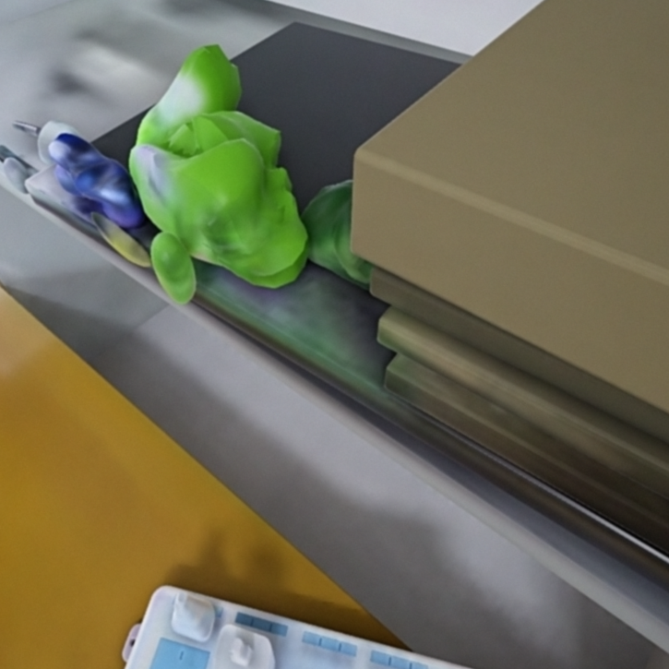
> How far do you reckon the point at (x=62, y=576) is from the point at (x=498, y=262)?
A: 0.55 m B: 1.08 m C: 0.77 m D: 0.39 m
D
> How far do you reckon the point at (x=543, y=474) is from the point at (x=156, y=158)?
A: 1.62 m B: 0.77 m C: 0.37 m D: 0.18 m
D
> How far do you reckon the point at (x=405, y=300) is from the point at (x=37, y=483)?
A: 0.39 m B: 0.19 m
A
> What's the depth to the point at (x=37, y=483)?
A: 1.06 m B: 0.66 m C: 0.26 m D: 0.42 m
D
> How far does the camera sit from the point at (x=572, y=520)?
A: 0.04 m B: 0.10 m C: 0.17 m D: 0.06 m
C
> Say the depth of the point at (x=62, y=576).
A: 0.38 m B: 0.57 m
A
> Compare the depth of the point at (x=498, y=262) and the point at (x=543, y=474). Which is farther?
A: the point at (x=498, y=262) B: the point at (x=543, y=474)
B
